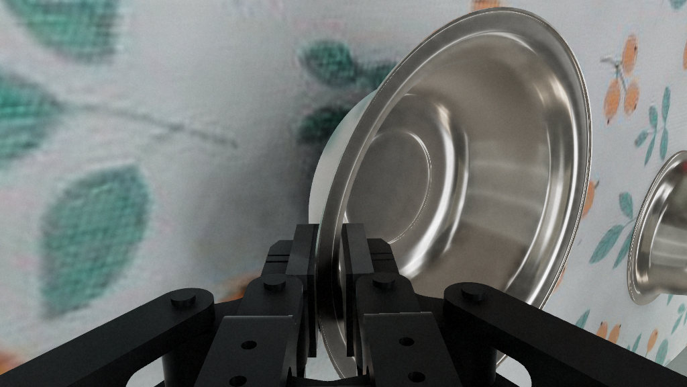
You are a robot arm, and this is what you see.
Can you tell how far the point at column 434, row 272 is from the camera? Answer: 8.6 inches
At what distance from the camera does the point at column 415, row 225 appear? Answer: 8.6 inches
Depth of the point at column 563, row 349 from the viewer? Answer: 3.6 inches
